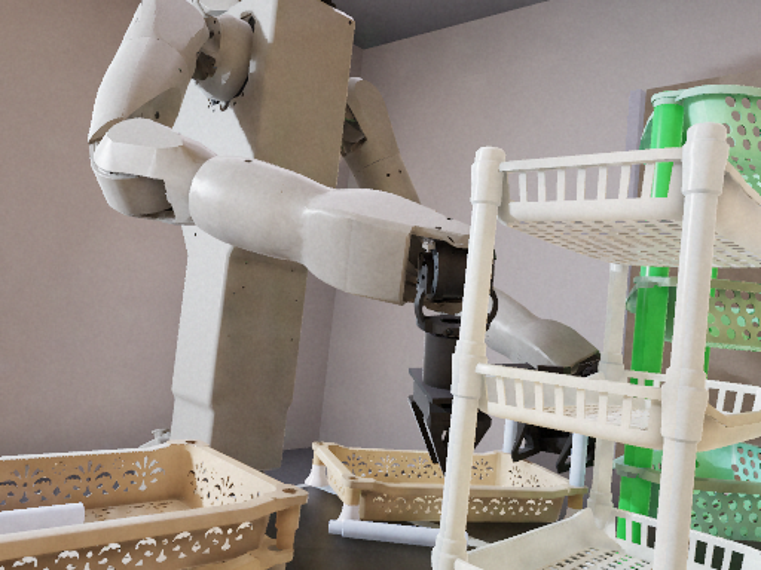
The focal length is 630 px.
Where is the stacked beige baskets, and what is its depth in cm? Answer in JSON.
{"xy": [128, 520], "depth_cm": 40.9}
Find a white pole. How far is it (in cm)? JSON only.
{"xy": [419, 533], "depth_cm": 67.5}
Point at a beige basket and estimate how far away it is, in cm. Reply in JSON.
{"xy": [342, 475], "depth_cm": 71.8}
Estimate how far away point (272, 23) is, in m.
1.096
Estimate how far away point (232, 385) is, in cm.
113.3
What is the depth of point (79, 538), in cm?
38.1
